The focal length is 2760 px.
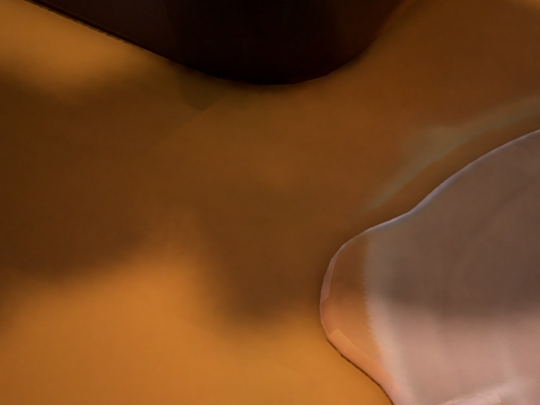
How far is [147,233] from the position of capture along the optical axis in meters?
0.502

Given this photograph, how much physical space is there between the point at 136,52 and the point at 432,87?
2.34 inches

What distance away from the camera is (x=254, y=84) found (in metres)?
0.545

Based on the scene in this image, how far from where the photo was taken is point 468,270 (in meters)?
0.495

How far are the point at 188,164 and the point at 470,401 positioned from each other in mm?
91

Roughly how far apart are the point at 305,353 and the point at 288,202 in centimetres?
4.5

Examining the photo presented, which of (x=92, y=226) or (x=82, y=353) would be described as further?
(x=92, y=226)

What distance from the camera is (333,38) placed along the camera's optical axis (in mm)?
551

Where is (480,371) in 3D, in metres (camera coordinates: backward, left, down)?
(-0.471, -0.036, 0.029)

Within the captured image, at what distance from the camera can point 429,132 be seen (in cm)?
53.4

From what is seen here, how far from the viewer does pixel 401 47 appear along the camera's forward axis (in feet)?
1.836

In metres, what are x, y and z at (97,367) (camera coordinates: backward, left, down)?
(-0.469, 0.029, 0.028)

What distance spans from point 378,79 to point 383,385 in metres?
0.099

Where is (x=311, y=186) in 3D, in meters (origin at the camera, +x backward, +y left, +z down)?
(-0.517, -0.008, -0.003)

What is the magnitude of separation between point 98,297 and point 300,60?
0.084m

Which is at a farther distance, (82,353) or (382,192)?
(382,192)

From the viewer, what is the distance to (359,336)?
47.4cm

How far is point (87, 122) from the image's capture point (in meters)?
0.531

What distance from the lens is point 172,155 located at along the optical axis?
523 millimetres

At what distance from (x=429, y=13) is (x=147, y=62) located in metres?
0.062
